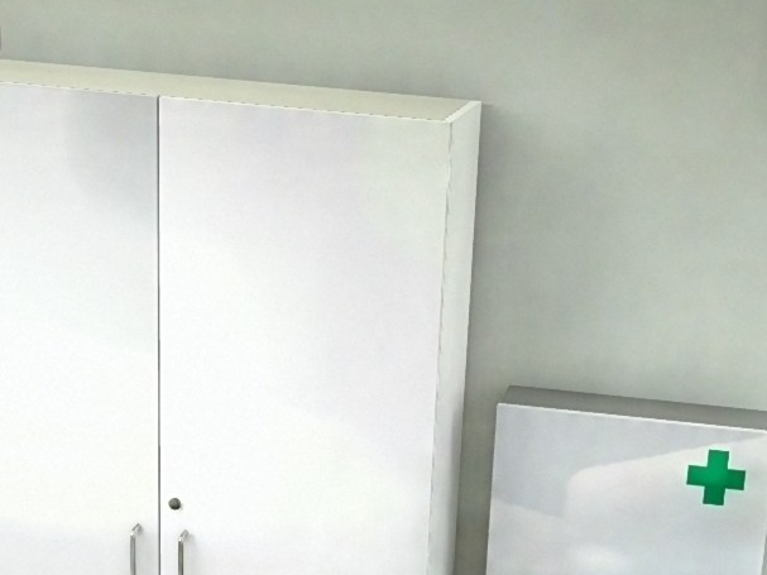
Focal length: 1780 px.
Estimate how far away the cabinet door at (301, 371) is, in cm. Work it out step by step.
True size ≈ 46.9 cm
Edges: (160, 364), (438, 379)
Apparent size = √((438 − 160)² + (379 − 364)²) = 278 px
Distance = focal length × true size ÷ apparent size = 1780 × 46.9 ÷ 278 = 300.3 cm
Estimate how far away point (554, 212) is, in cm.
312.3
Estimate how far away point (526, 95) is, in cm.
306.0
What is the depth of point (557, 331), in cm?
319.6
